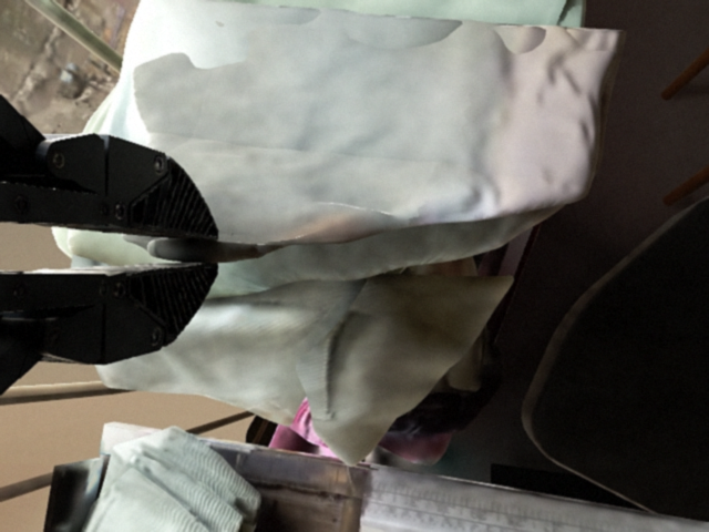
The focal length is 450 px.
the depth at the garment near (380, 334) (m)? 0.258 m
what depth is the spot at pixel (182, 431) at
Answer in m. 0.384 m
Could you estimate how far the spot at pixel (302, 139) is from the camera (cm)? 25.3 cm
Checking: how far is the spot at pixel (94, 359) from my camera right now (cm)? 11.8 cm
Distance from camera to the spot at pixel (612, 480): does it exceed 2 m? Nope
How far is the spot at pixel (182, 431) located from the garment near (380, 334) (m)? 0.228 m
